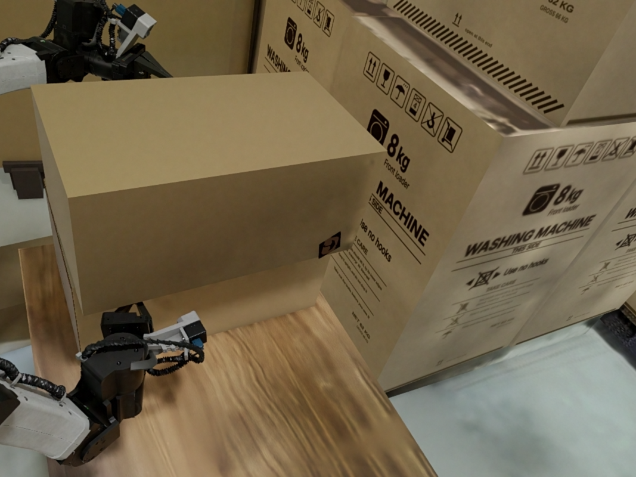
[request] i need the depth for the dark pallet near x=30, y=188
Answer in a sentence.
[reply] It's 2.20m away.
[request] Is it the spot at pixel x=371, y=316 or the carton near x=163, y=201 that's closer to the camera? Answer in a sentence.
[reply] Pretty sure it's the carton near x=163, y=201.
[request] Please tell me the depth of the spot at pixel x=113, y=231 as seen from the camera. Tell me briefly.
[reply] 0.67m, roughly.
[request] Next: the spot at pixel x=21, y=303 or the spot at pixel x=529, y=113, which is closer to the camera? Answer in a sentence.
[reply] The nearer one is the spot at pixel x=529, y=113.
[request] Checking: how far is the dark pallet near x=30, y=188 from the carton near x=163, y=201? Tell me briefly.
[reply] Around 1.86m.
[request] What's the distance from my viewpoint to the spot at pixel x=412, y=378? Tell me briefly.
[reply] About 1.76m from the camera.
